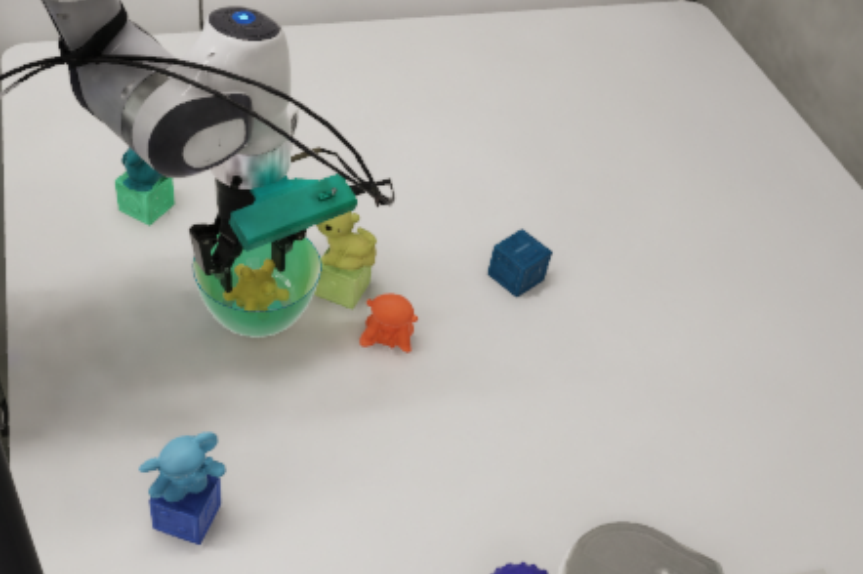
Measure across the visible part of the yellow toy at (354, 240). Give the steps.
Real size ≈ 5.5 cm
Edge pixels: (330, 244), (374, 237)
Size in pixels = √((374 − 330)² + (244 − 237)²) = 45 px
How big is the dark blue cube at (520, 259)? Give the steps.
Real size ≈ 7.2 cm
Edge pixels: (501, 284), (537, 240)
Size in pixels = √((537 − 501)² + (284 − 240)²) = 57 px
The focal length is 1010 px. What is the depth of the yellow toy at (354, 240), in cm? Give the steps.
Depth = focal length × real size ÷ size in pixels = 1010 × 5.5 ÷ 45 = 123.4 cm
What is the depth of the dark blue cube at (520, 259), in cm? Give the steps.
Depth = focal length × real size ÷ size in pixels = 1010 × 7.2 ÷ 57 = 127.6 cm
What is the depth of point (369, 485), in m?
1.091
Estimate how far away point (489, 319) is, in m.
1.270
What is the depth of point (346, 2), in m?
1.686
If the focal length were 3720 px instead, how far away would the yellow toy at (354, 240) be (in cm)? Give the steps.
Depth = focal length × real size ÷ size in pixels = 3720 × 5.5 ÷ 45 = 454.7 cm
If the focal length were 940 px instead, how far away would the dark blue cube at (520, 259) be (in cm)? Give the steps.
Depth = focal length × real size ÷ size in pixels = 940 × 7.2 ÷ 57 = 118.7 cm
